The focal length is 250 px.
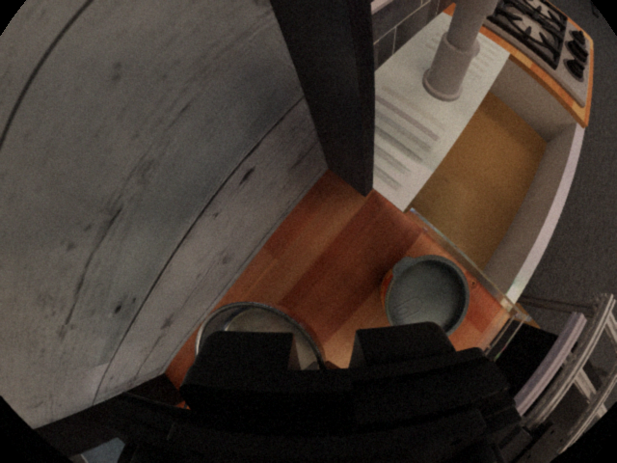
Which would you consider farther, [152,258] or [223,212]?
[223,212]

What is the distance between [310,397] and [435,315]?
6.46 inches

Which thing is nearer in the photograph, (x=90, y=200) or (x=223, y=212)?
(x=90, y=200)

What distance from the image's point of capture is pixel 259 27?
0.233 feet

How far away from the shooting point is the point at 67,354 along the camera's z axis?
0.084 m

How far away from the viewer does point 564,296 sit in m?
0.566

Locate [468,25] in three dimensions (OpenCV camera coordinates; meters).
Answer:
(0.132, -0.170, 0.127)

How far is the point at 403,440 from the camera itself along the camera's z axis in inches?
0.96

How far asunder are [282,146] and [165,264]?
3.94 inches

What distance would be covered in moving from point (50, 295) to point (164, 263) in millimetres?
69

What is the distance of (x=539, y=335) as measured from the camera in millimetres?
327

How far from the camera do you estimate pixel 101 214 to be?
0.236 ft

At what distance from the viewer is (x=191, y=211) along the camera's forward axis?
120mm

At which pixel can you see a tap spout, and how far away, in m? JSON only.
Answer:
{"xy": [472, 18], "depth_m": 0.118}

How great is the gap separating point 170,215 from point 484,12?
188 mm

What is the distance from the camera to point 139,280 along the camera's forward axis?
0.374 feet

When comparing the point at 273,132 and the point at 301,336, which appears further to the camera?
the point at 301,336

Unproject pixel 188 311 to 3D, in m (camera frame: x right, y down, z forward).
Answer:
(-0.105, 0.070, 0.196)
